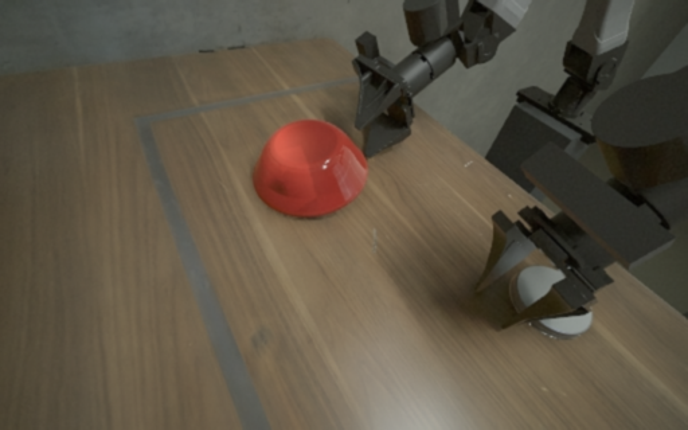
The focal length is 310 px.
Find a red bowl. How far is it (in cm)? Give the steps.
Position in the image: (304, 160)
Edge pixels: (272, 208), (345, 134)
Apparent size = sqrt((345 - 272)^2 + (208 - 134)^2) = 104 px
True size ≈ 13.7 cm
Distance from the camera = focal length * true size / apparent size = 310 * 13.7 / 104 = 40.8 cm
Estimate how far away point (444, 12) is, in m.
0.431
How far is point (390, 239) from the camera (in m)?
0.398
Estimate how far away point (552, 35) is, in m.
1.313
